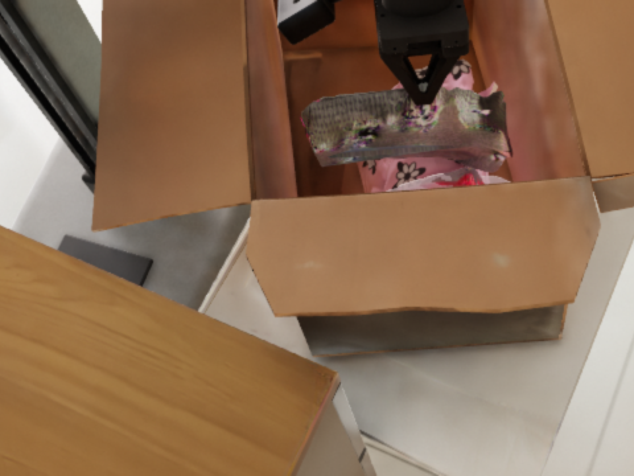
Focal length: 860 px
How much extra depth does the spot at [180, 32] have over the spot at [361, 204]?
A) 16.5 centimetres
B) 8.9 centimetres
B)

Give me the range from the camera to the folded grey garment near [340, 123].
A) 76.8 centimetres
B) 38.6 centimetres
C) 19.4 centimetres
D) 152.8 centimetres
A)

Let me know the depth of the spot at [115, 126].
A) 12.0 centimetres
B) 64.5 centimetres
C) 21.1 centimetres
D) 36.9 centimetres
B)

Camera distance of the spot at [266, 255]?
A) 25.6 centimetres
B) 79.8 centimetres
C) 54.6 centimetres
D) 37.4 centimetres
C)

What's the camera depth reading for the spot at [229, 82]?
A) 37.7 centimetres
B) 107.9 centimetres
C) 22.2 centimetres
D) 63.8 centimetres
D)

How much deeper does the spot at [501, 3] sit in the image than the spot at [554, 97]?
A) 17.4 centimetres
B) 8.8 centimetres
A)

Judging from the image, how far is the spot at [501, 3] from the folded grey garment near [340, 123]?
A) 5.3 centimetres
B) 13.5 centimetres
C) 8.5 centimetres
D) 21.4 centimetres
D)

